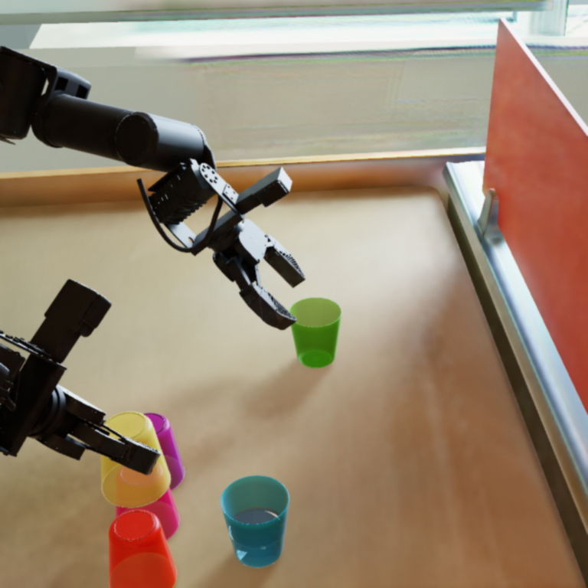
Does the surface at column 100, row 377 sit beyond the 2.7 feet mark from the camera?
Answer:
Yep
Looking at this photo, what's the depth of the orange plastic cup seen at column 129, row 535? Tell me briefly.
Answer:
Estimated at 3.5 feet.
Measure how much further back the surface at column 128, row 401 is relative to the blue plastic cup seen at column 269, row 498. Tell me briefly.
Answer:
My estimate is 0.8 feet.
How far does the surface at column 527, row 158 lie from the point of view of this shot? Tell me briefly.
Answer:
The depth is 4.7 feet.
